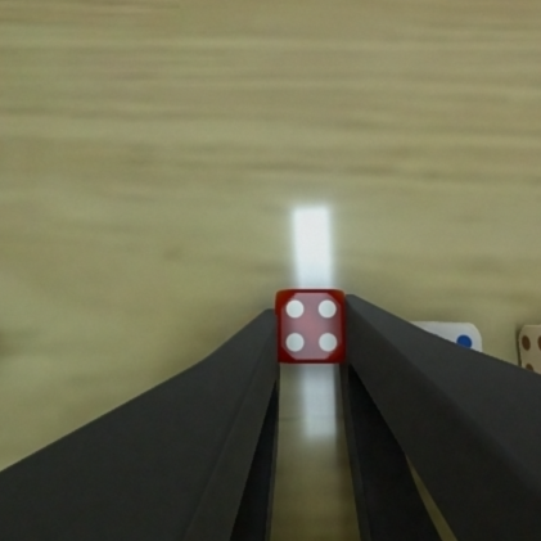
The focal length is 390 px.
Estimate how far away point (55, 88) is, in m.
0.106
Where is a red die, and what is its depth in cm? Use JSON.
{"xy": [303, 323], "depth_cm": 7.2}
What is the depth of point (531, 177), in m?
0.099
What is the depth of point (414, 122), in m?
0.103
